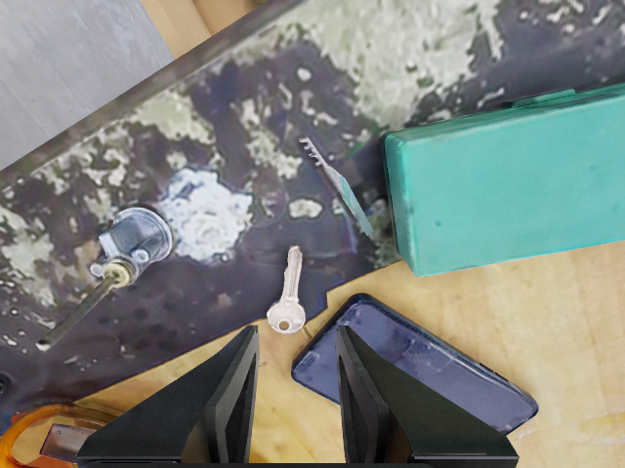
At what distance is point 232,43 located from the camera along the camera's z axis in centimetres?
14.5

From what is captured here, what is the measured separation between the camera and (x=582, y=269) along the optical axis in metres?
0.199

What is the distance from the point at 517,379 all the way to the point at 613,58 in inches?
7.84

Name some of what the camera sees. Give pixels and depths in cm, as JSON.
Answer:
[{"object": "small silver key", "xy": [296, 319], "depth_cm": 20.2}, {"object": "green box", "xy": [600, 188], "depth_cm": 14.3}, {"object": "flat comb pick", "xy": [359, 214], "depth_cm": 17.8}, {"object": "silver lock cylinder", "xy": [125, 257], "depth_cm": 15.8}]

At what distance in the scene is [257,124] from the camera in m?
0.159

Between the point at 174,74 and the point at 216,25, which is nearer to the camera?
the point at 174,74

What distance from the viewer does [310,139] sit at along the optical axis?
6.43 inches

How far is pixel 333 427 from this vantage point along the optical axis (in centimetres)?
24.6

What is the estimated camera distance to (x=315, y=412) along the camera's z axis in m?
0.239

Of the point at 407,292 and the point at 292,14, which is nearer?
the point at 292,14

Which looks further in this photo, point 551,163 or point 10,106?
point 10,106

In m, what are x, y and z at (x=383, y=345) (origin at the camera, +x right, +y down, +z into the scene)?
(0.043, 0.069, 0.203)

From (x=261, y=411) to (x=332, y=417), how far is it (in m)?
0.053

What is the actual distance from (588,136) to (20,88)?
4.333ft

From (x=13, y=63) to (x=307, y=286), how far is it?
4.047ft

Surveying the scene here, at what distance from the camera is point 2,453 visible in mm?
176

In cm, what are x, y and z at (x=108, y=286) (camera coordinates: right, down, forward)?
(-9.6, 2.5, 14.9)

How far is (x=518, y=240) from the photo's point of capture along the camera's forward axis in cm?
15.1
